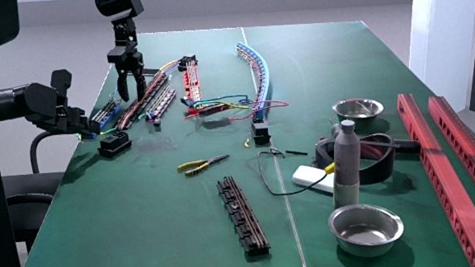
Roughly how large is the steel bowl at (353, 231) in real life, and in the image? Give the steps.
Real size ≈ 15.1 cm
Edges: (330, 230), (403, 230)
Size in the image = 403 - 330 = 73 px
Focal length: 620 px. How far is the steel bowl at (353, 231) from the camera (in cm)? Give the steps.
Depth = focal length · real size / size in the image = 620 · 15.1 / 73 = 128.2 cm
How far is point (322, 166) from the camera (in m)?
1.640
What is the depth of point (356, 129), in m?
1.907
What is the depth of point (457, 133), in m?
1.725
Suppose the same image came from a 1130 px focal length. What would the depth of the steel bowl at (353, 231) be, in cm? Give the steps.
Depth = focal length · real size / size in the image = 1130 · 15.1 / 73 = 233.7 cm
